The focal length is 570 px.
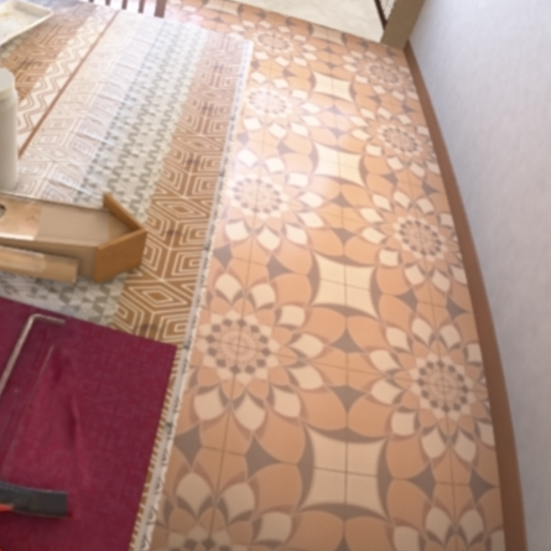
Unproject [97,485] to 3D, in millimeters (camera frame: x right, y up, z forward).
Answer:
(-207, -265, 640)

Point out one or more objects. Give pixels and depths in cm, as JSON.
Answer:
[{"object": "white plastic tray", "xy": [14, 21], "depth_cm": 123.1}, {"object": "light brown container", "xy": [91, 233], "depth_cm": 80.3}]

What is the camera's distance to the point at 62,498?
583 mm

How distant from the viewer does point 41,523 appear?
0.586 metres

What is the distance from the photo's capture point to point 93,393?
71.7 cm

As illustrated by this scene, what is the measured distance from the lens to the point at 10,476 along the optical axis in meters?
0.607

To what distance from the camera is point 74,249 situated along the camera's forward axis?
78.0 cm

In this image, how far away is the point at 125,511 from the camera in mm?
632

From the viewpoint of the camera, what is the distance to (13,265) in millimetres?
751

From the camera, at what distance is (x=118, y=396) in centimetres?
72.6
